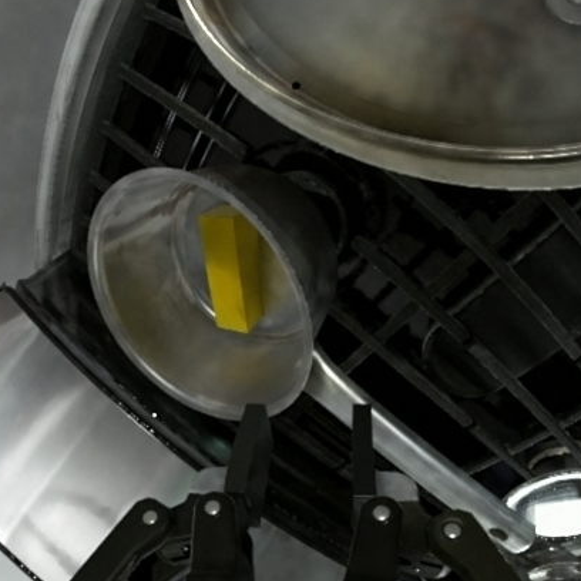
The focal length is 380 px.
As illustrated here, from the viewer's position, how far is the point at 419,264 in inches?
11.12

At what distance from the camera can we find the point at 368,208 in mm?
277

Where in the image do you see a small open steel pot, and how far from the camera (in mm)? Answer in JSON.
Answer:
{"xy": [275, 362], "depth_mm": 252}

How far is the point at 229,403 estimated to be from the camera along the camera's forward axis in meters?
0.232

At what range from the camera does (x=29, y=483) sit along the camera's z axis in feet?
0.748

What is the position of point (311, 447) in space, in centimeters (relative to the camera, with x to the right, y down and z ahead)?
(1.8, 15.3, 34.6)

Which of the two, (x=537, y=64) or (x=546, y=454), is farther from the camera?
(x=546, y=454)

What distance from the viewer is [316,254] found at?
19.4 cm

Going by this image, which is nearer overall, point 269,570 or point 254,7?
point 254,7

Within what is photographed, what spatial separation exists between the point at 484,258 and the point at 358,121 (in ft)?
0.426

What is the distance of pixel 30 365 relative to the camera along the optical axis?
28.3 cm

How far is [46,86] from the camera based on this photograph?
283 millimetres

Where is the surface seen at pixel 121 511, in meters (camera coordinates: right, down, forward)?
(-0.144, 0.168, 0.247)

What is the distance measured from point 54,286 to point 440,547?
42.1cm

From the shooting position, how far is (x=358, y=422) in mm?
114

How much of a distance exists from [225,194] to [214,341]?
0.152 meters

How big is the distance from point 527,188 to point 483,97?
0.094 ft
